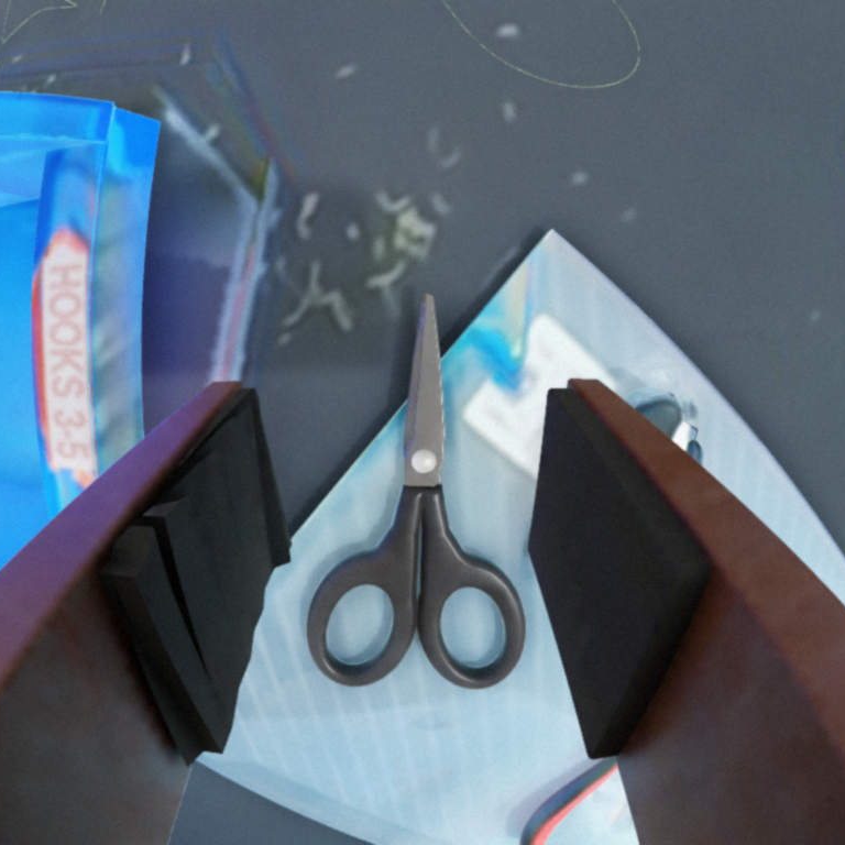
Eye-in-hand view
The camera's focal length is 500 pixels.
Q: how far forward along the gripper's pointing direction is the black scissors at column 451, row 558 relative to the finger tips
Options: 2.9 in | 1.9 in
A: 1.9 in
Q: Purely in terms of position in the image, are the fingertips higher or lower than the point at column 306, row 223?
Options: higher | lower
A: lower
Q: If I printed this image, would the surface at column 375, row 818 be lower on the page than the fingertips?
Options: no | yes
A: yes
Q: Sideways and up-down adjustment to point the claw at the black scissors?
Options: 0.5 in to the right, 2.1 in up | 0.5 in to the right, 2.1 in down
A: 0.5 in to the right, 2.1 in down
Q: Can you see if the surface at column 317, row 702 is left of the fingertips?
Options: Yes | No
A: Yes
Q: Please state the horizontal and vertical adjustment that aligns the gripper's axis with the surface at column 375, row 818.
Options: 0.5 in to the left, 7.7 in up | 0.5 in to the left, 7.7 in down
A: 0.5 in to the left, 7.7 in down
